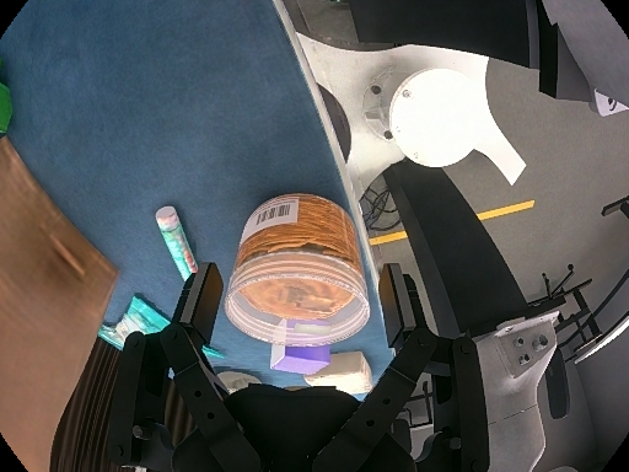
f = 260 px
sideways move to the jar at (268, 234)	1.6 cm to the left.
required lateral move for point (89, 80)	Left.
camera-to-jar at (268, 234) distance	13.3 cm.
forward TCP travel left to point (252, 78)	5.0 cm.
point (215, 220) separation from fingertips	8.3 cm.
